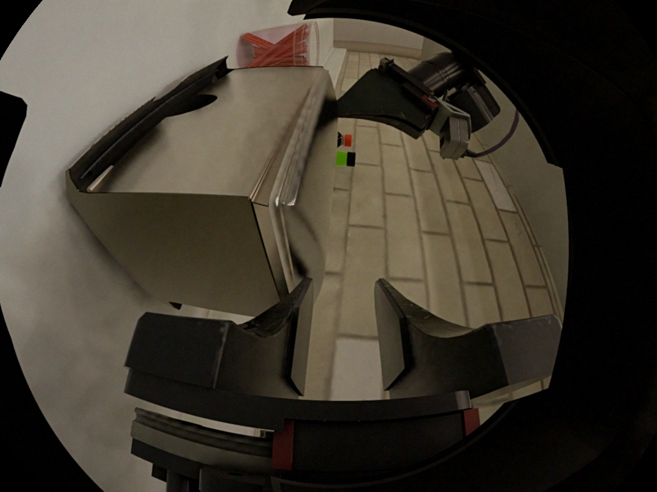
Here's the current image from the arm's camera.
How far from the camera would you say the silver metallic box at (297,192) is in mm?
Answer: 114 mm
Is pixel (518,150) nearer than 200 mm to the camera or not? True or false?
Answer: False
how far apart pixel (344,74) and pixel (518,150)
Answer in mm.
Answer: 935 mm
